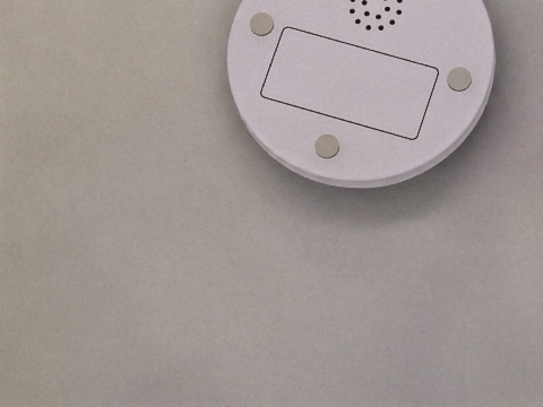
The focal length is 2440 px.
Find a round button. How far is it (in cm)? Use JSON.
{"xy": [319, 65], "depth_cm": 79.8}
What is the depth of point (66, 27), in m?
0.86
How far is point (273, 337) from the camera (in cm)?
81.1
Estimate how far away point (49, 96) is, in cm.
84.8
